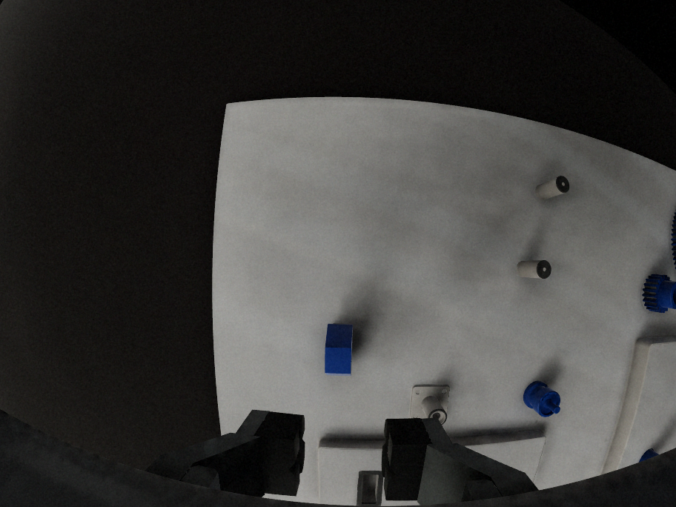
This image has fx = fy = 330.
How far must the arm move sideways so the gripper is aligned with the small blue gear at (654, 296) in centimetres? No need to be exact.
17cm to the right
How far forward of the tool tip is the surface at (242, 230), along the tool axis in centimetres? No need to be exact.
5cm
If the end effector should aim straight at the surface at (488, 129), what in-plane move is needed in centimetres? No need to be exact.
7cm to the right and 12cm up
You're trying to reach the surface at (242, 230). Move left or right?
left
Where do I need to move, side to side and up and down, to be pointing at the small blue block at (341, 339) in centimetres? No need to be exact.
0cm to the left and 2cm up
I want to point straight at the small blue gear at (654, 296). In my camera view, up or down?
up
In gripper-forward terms, how far away is the small blue gear at (654, 296) from the tips in centimetres? No need to be exact.
4cm
